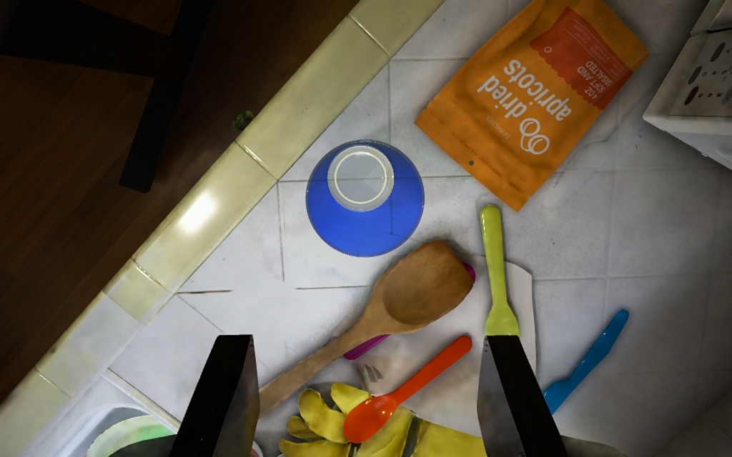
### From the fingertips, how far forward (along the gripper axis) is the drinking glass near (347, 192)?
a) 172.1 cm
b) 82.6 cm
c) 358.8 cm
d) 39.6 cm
d

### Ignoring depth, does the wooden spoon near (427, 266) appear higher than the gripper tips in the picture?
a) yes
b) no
a

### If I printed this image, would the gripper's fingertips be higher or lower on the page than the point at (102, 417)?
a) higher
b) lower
a

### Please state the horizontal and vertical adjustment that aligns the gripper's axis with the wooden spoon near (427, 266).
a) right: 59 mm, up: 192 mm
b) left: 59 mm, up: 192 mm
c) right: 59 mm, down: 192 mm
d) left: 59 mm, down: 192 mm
c

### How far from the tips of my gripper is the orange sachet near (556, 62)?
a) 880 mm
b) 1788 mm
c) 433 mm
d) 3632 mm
c

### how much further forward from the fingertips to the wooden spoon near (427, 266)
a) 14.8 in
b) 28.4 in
a

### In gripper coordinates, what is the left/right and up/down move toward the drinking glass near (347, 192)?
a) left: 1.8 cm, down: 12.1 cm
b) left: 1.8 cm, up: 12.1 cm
a

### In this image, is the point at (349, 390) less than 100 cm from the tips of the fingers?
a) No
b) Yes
b

